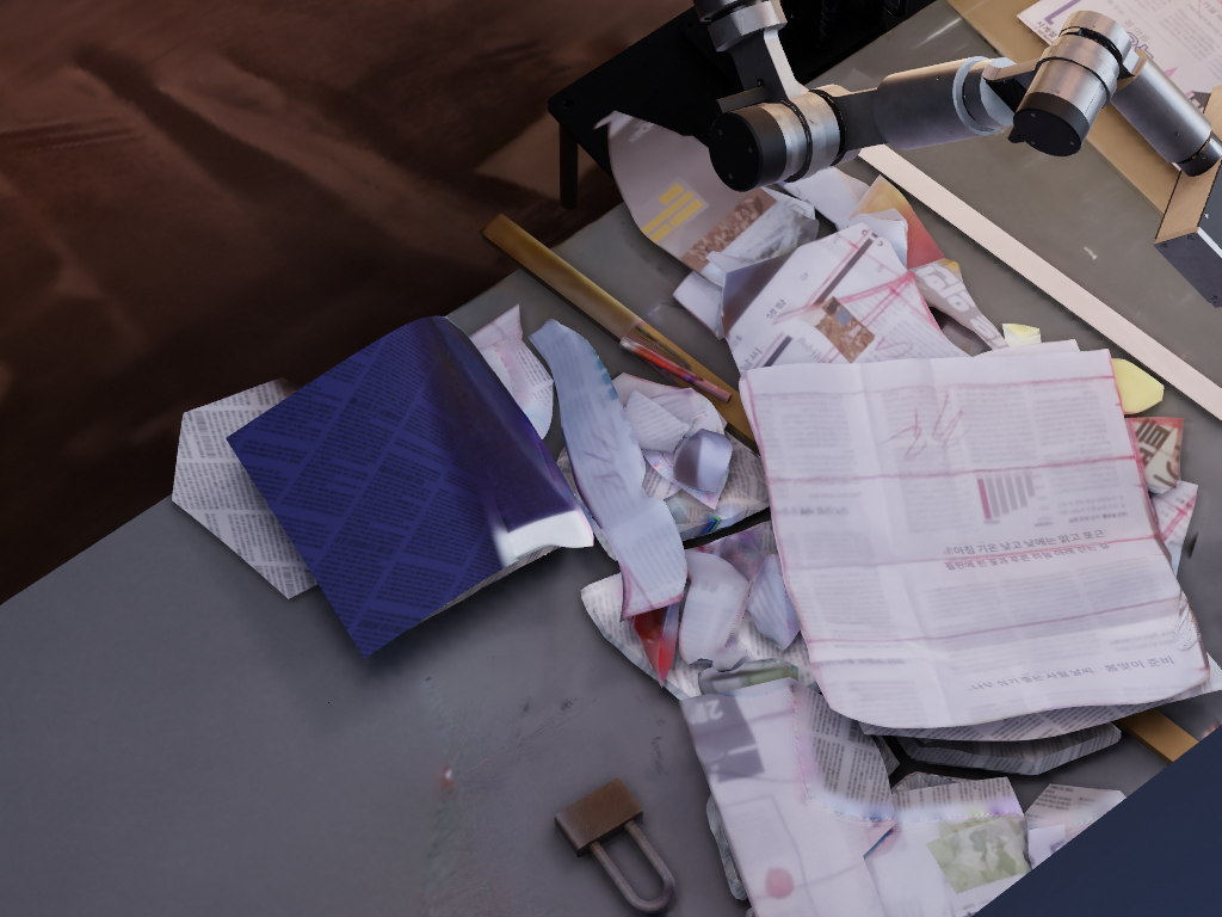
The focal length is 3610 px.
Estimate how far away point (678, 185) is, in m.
3.03
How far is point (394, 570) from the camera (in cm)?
279.9
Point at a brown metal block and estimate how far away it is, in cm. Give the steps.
Position in the image: (592, 820)
Endpoints: (584, 797), (663, 909)
Size in the image = √((663 - 584)² + (909 - 797)²) = 137 px
Actual size ≈ 10.7 cm
Depth = focal length · actual size / size in the image = 3610 · 10.7 / 137 = 281.9 cm
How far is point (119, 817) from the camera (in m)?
2.76
